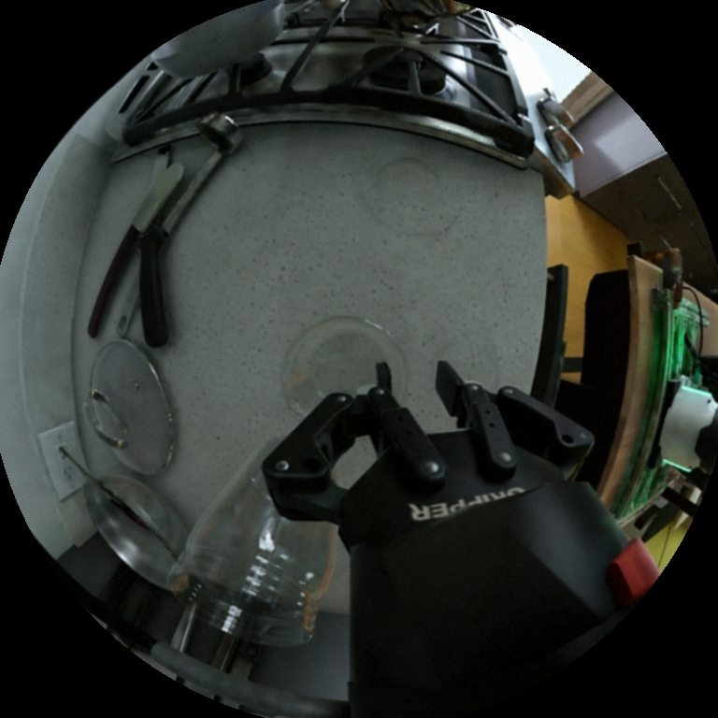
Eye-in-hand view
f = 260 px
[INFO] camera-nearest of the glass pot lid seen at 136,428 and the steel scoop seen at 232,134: steel scoop
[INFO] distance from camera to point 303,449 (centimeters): 8.4
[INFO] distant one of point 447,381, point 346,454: point 346,454
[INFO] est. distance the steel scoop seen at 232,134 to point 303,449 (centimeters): 28.2
